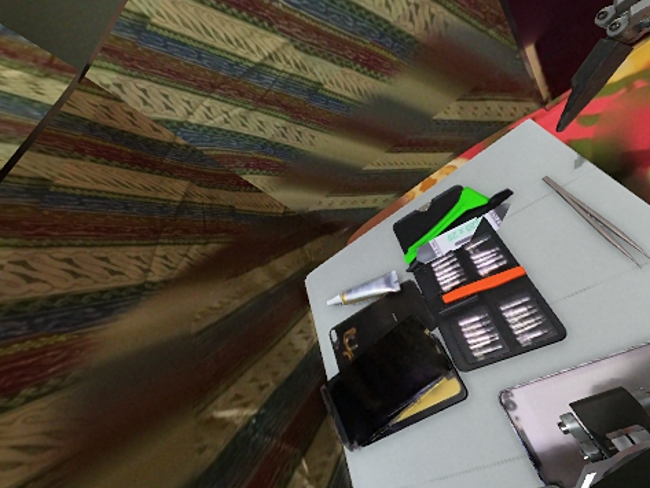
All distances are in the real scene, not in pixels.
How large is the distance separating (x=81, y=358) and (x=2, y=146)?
0.194m

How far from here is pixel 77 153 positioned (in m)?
0.285

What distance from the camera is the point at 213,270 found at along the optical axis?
1.110ft

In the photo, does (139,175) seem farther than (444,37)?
No

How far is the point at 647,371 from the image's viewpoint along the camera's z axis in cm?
20.9

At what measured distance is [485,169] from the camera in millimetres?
350

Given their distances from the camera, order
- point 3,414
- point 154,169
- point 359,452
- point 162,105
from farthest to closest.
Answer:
point 162,105, point 154,169, point 359,452, point 3,414

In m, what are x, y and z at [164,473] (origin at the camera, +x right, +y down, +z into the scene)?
(-0.114, 0.163, 0.196)

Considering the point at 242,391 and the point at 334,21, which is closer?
the point at 242,391

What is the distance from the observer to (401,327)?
32.9 centimetres

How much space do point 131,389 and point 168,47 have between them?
38.6 cm

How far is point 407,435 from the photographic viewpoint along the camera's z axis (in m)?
0.294

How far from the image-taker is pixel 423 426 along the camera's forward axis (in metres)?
0.287

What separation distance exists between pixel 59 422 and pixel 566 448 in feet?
1.186

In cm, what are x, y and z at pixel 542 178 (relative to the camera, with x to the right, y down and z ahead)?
(23.8, -7.2, 30.6)

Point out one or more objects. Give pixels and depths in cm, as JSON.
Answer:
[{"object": "silver glue tube", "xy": [362, 289], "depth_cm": 37.5}, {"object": "black phone back cover", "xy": [390, 311], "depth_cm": 35.4}, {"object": "black screwdriver bit case", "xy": [517, 304], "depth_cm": 26.9}, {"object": "black screen", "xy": [407, 366], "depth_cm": 30.9}]

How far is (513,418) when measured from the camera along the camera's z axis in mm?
246

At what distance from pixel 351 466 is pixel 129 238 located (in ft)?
1.131
